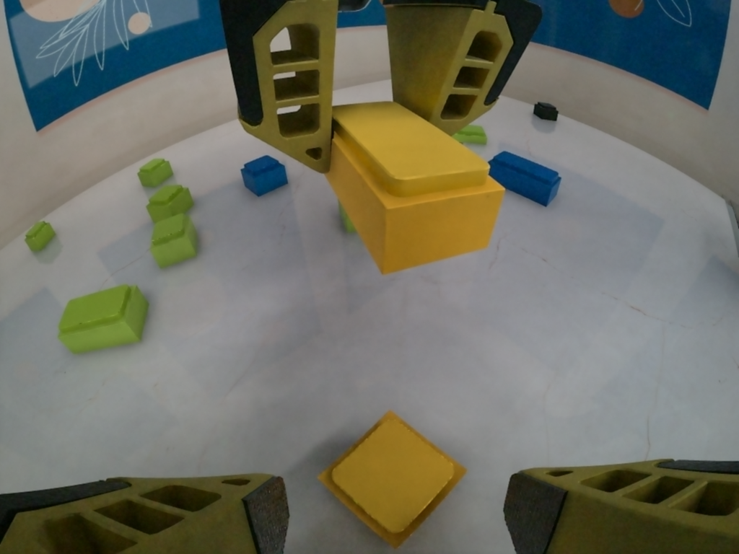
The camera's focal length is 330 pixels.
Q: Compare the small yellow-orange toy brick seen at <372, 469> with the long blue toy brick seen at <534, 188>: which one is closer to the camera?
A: small yellow-orange toy brick
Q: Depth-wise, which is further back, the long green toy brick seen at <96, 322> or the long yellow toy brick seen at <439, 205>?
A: long green toy brick
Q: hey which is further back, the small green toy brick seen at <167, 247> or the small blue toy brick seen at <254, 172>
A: small blue toy brick
